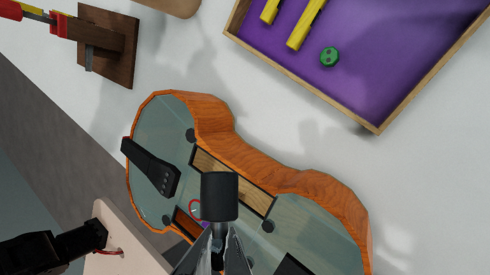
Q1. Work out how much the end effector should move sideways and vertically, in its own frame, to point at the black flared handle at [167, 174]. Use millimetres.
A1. 61 mm to the left, 25 mm down.

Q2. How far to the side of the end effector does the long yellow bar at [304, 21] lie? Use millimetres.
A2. 60 mm to the right.

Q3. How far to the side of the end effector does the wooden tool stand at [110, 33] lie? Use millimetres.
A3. 164 mm to the left.

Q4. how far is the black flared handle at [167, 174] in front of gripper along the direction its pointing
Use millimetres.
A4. 98 mm.

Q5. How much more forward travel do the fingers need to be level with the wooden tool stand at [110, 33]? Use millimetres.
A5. 248 mm.

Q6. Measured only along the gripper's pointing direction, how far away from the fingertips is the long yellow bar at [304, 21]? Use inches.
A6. 4.9 in.

